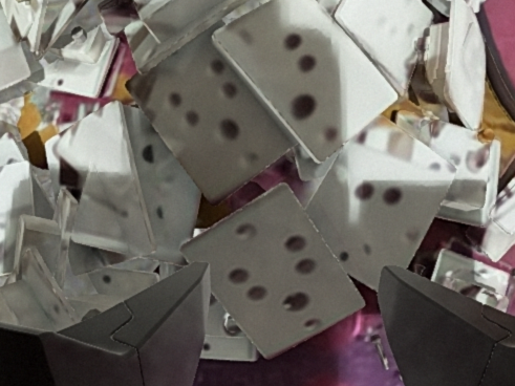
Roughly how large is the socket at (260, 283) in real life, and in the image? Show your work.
Real size ≈ 4.3 cm
Edge pixels: (223, 308), (325, 241)
Apparent size = √((325 − 223)² + (308 − 241)²) = 122 px
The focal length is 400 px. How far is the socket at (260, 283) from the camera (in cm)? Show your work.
Depth = focal length × real size / apparent size = 400 × 4.3 / 122 = 14.1 cm
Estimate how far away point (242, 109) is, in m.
0.14
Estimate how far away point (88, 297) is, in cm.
14.0
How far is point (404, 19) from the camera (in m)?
0.16
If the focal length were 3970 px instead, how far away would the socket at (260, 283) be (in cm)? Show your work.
Depth = focal length × real size / apparent size = 3970 × 4.3 / 122 = 139.9 cm
